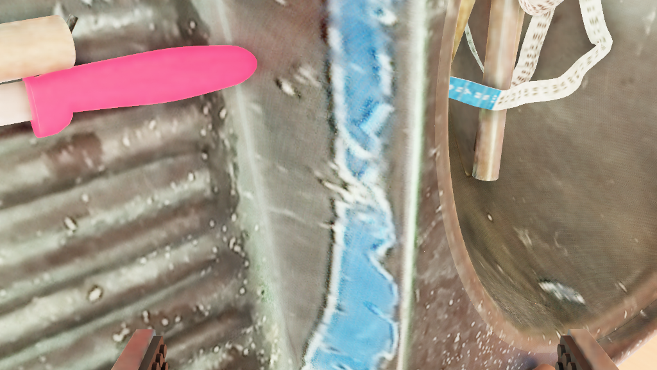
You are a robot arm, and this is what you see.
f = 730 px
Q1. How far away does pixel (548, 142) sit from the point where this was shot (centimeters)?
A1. About 61.7 centimeters.

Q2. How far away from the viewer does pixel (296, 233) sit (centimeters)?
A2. About 34.4 centimeters.

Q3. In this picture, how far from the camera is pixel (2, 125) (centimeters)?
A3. About 26.2 centimeters.

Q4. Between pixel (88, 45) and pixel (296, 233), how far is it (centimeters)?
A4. About 12.5 centimeters.

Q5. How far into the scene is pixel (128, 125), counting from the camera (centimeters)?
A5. About 30.1 centimeters.

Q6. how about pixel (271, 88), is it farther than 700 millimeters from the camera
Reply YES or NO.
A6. NO.

